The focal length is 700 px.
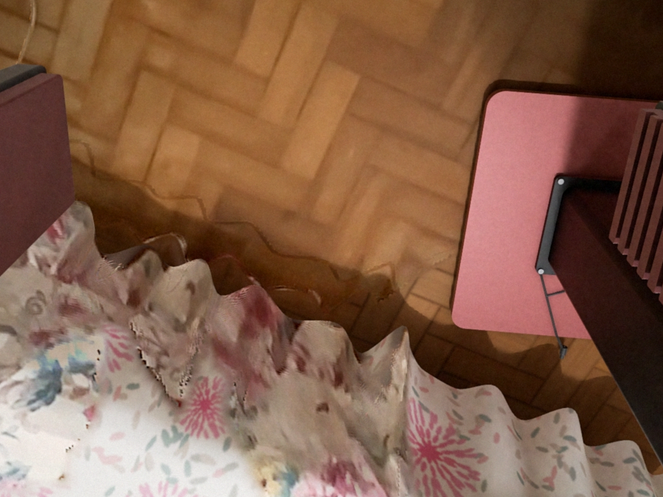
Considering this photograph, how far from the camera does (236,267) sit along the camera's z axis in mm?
1390

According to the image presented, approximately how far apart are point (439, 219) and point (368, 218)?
0.134m

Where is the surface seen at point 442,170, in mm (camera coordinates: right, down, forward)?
(204, -143, 1290)

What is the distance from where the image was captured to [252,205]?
1332mm

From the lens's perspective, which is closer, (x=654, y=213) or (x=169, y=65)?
(x=654, y=213)

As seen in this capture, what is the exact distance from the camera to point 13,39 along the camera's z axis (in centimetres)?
121.5

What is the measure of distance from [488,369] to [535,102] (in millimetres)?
572

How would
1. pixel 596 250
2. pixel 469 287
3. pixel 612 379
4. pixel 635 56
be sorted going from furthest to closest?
pixel 612 379 > pixel 469 287 > pixel 635 56 > pixel 596 250

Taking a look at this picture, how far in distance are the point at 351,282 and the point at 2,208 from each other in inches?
51.55

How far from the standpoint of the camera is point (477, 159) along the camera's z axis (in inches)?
49.02

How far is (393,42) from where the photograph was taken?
1196mm

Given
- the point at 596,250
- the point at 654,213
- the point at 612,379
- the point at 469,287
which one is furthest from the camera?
the point at 612,379

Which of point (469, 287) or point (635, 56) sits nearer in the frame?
point (635, 56)

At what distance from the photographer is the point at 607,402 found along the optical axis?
1494 millimetres

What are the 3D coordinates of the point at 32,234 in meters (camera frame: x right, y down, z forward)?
(-0.043, -0.002, 0.099)

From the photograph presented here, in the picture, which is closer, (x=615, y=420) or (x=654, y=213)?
(x=654, y=213)

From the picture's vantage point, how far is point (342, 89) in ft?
4.043

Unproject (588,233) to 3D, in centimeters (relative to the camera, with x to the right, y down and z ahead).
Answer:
(40.3, -2.3, 110.6)

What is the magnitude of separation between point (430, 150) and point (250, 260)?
16.08 inches

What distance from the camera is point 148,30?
1.200 meters

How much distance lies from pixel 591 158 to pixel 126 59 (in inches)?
32.82

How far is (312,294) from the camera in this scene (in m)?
1.409

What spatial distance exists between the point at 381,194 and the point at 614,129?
420 mm
